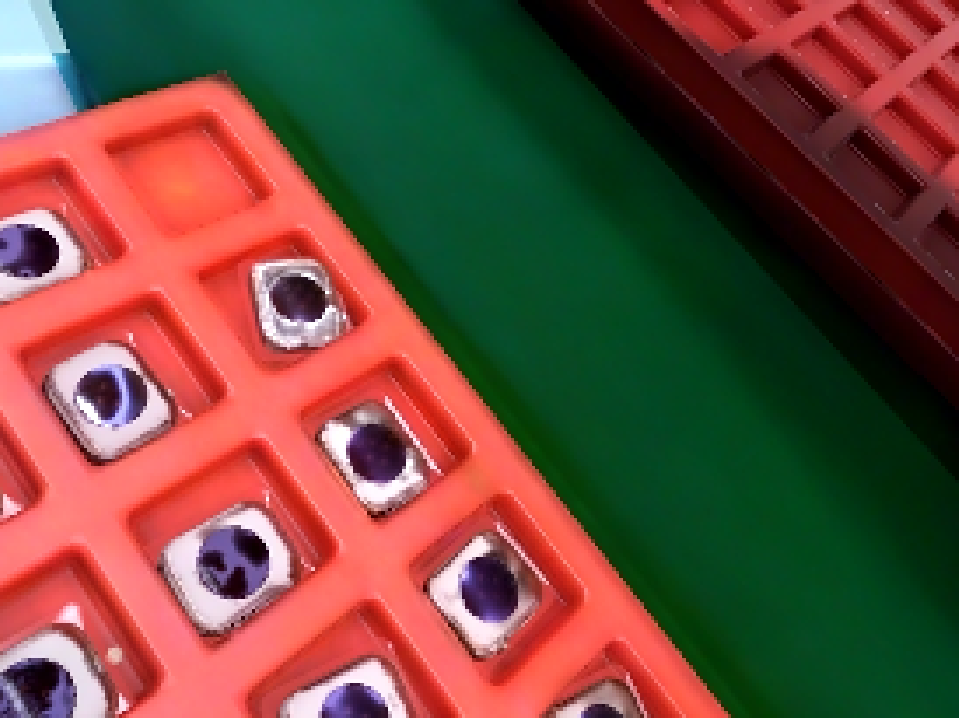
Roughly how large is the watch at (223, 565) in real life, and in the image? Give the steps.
Actual span ≈ 4.6 cm
Edge pixels: (175, 597), (287, 525)
Span in the image = √((287 - 175)² + (597 - 525)²) = 133 px
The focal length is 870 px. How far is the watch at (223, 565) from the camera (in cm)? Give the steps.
Depth = focal length · actual span / span in the image = 870 · 4.6 / 133 = 30.1 cm
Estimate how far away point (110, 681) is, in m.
0.278
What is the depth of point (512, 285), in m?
0.463
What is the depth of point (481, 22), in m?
0.577
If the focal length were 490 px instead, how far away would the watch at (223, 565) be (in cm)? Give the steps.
Depth = focal length · actual span / span in the image = 490 · 4.6 / 133 = 16.9 cm
